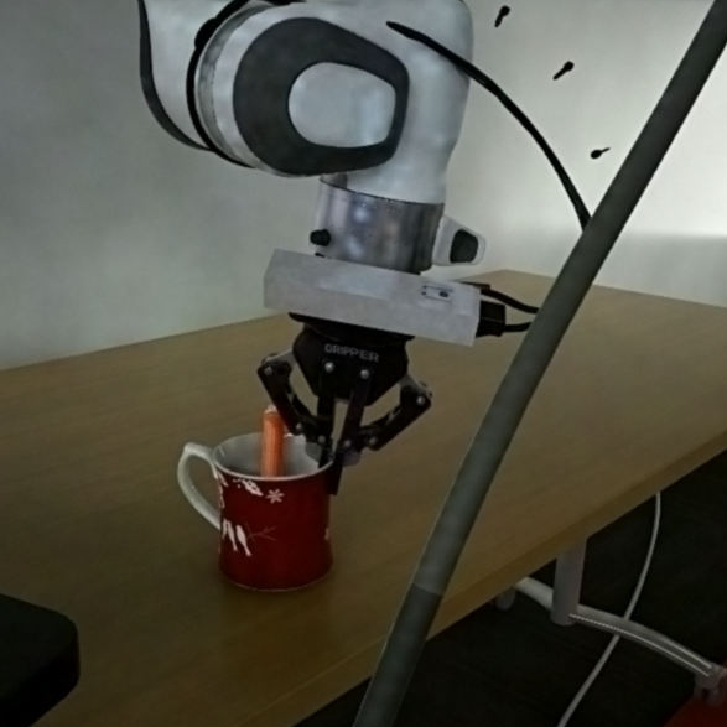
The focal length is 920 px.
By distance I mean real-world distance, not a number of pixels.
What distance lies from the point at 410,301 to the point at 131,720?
0.299 metres

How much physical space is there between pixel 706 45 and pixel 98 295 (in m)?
1.259

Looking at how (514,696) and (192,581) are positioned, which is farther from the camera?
(514,696)

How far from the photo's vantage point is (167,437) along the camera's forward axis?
986 mm

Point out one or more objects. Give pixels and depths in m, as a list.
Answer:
- red mug (252, 522): 0.672 m

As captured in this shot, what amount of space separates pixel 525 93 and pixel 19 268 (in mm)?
1188

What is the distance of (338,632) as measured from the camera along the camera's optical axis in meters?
0.636

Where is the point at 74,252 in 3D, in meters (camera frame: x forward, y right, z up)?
(1.256, -0.389, 0.150)

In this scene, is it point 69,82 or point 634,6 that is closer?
point 69,82

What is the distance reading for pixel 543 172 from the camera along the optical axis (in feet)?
6.861

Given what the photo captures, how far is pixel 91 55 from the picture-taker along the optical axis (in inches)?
47.89

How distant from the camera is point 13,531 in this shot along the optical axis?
2.513 feet

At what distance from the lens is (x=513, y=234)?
2055 millimetres

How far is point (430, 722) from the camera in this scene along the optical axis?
1.689m

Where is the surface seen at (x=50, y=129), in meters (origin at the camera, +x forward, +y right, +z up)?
(1.195, -0.400, 0.298)

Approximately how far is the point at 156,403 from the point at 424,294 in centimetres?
60.6

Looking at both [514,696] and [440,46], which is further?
[514,696]

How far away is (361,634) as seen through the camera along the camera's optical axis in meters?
0.634
